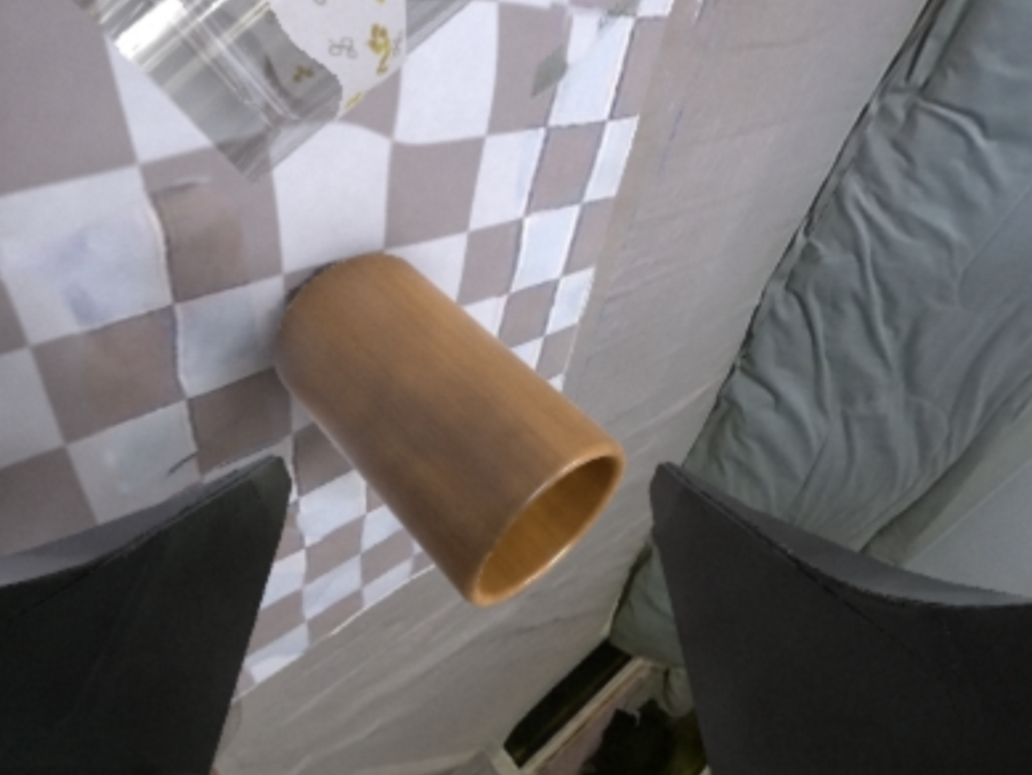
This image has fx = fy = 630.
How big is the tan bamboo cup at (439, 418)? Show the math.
True size ~ 13.6 cm
Edge pixels: (305, 284), (569, 548)
Size in the image = sqrt((569 - 305)**2 + (548 - 284)**2) = 373 px
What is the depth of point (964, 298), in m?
0.811
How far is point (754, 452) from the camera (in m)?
1.035
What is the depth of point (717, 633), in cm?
11.2
